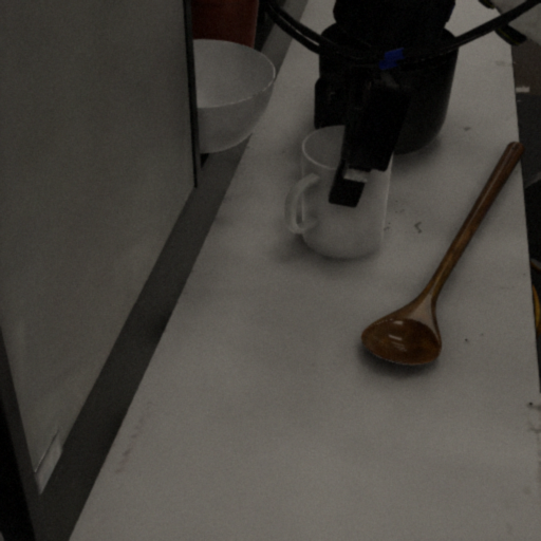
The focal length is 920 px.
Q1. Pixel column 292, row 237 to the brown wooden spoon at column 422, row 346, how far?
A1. 16 centimeters.

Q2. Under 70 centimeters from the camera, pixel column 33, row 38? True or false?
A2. True.

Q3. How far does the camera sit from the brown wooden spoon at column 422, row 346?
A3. 63 centimeters.

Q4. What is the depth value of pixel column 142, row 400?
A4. 60 centimeters.

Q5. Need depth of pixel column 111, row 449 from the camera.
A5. 56 centimeters.

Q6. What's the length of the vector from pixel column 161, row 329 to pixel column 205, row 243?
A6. 11 centimeters.

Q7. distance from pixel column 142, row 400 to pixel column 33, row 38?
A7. 29 centimeters.

